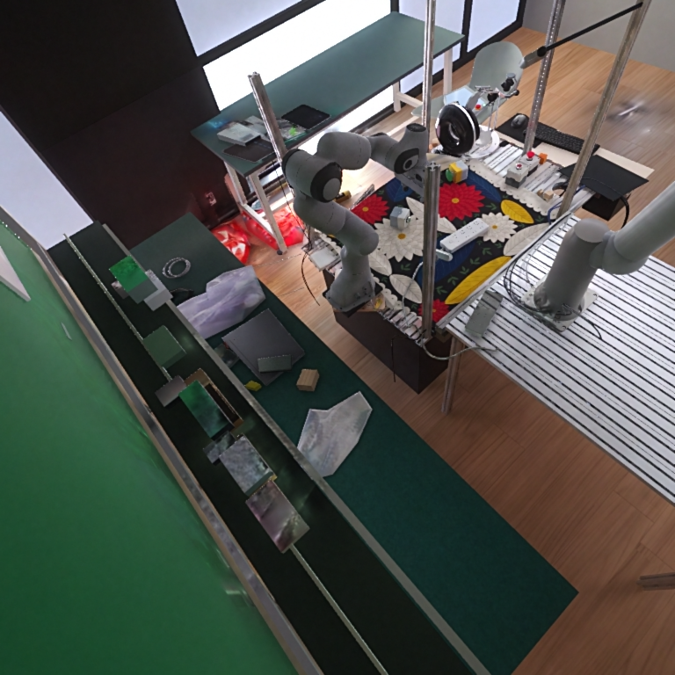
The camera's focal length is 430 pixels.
What's the distance from my viewpoint to the plastic sheet near (317,446)? Answer in m. Digits only.
1.55
How far does the camera sit from the shut laptop near (275,339)? Answer in m. Digits only.
1.81
How far does the camera sit from the grey rectangular block near (484,314)? Answer in m. Digits only.
1.65
